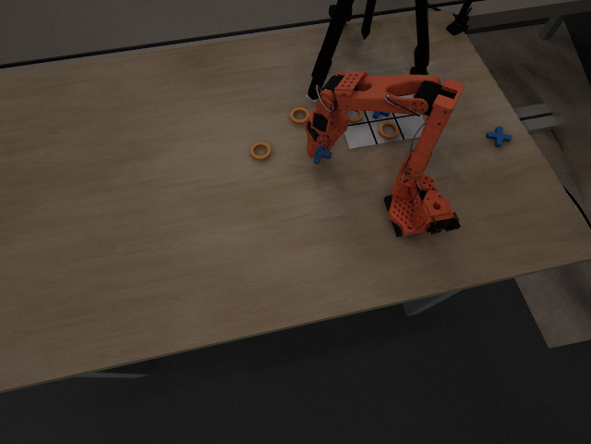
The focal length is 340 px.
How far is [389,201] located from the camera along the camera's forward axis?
630 millimetres

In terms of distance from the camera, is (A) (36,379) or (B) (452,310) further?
(B) (452,310)

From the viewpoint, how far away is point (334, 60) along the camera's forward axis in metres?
0.81

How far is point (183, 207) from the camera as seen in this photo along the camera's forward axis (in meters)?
0.64

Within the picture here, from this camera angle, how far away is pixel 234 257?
0.60 m

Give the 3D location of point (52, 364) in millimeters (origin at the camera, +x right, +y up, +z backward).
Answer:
(-377, -221, -523)

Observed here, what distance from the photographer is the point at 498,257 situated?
23.59 inches

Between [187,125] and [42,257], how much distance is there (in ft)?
1.21

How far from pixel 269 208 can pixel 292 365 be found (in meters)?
0.78

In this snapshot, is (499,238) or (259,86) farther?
(259,86)

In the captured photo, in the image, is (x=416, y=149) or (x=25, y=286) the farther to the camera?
(x=25, y=286)

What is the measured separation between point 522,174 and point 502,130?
11.0 cm

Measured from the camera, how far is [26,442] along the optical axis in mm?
1105

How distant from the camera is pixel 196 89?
30.25 inches

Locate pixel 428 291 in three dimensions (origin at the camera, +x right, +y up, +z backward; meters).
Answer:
(0.225, -0.118, -0.573)

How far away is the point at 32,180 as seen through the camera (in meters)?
0.66

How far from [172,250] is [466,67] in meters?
0.78
